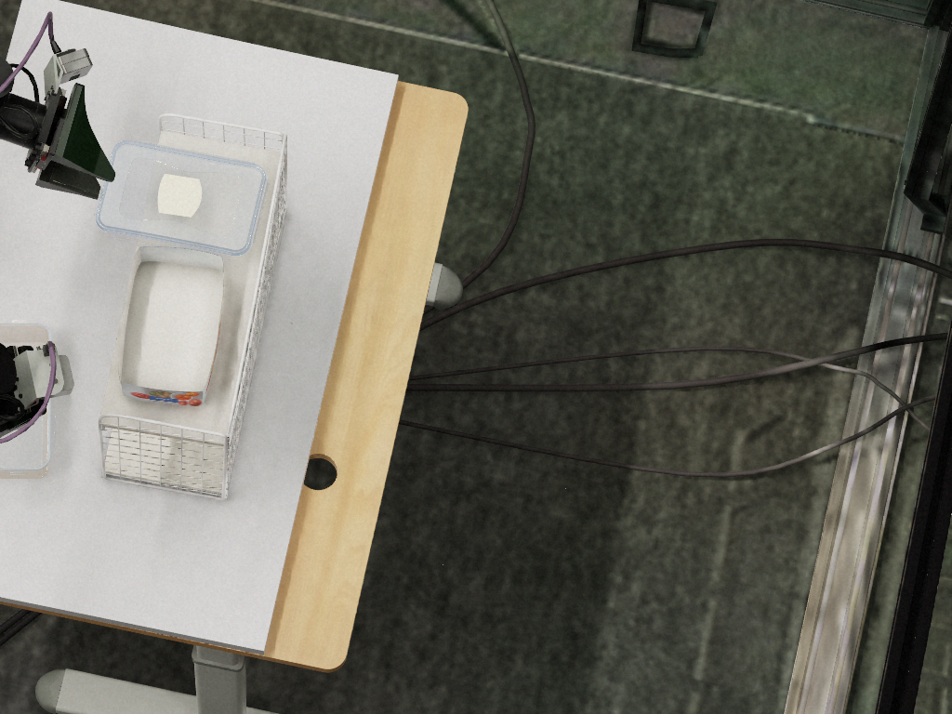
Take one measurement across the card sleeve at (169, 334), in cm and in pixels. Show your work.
Physical span ~ 19.4 cm
Edges: (161, 402), (180, 248)
Span in pixels = sqrt((180 - 161)**2 + (402 - 248)**2) = 155 px
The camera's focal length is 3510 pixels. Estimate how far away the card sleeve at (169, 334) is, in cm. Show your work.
Depth = focal length * physical span / span in pixels = 3510 * 19.4 / 155 = 439.3 cm
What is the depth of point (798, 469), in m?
5.075
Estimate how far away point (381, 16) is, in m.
5.287
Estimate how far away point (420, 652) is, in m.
4.946
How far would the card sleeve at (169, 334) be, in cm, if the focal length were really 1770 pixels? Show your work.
Depth = focal length * physical span / span in pixels = 1770 * 19.4 / 155 = 221.5 cm
